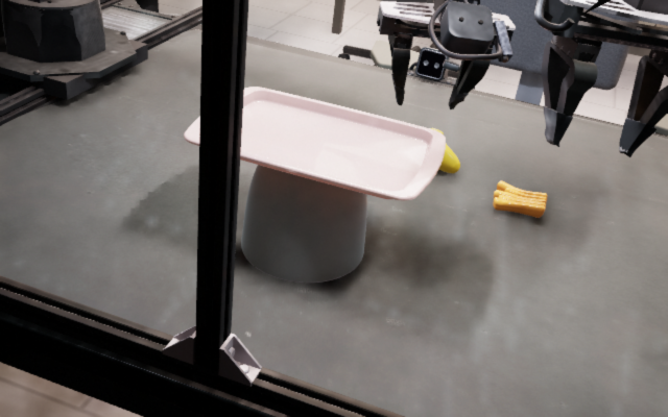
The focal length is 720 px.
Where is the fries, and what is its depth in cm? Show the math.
Pixel: (527, 202)
Edges: (493, 194), (545, 204)
Size in pixels = √((545 − 493)² + (204 − 194)²) = 53 px
True size ≈ 5.9 cm
Depth = focal length × true size ÷ size in pixels = 720 × 5.9 ÷ 53 = 80.2 cm
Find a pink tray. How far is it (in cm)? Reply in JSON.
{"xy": [329, 139], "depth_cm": 68.1}
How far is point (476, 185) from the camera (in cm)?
87.6
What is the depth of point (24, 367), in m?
0.655
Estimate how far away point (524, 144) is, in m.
0.994
